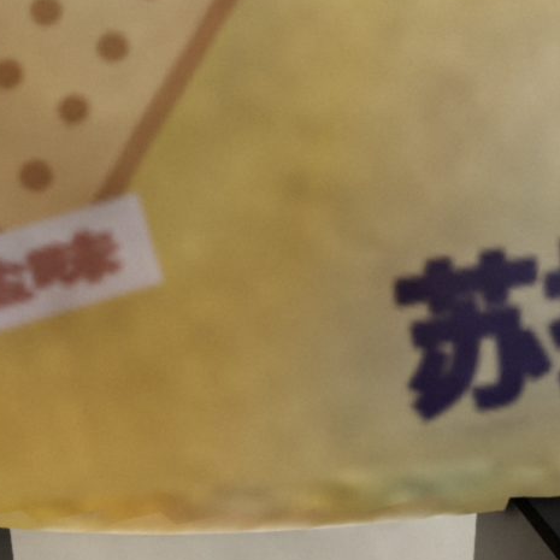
(1) Depth to the point at x=294, y=326, please.
Solution: approximately 57 millimeters
(2) Distance from the point at x=163, y=431 to the point at x=77, y=467?
Solution: approximately 9 millimeters
(3) Camera-to-point at x=77, y=467 range?
Solution: approximately 58 millimeters
(4) Depth estimate for the point at x=163, y=431, please.
Solution: approximately 57 millimeters
(5) Depth to the point at x=227, y=308, please.
Solution: approximately 58 millimeters
(6) I'd like the distance from the camera to the point at x=48, y=266.
Solution: approximately 59 millimeters
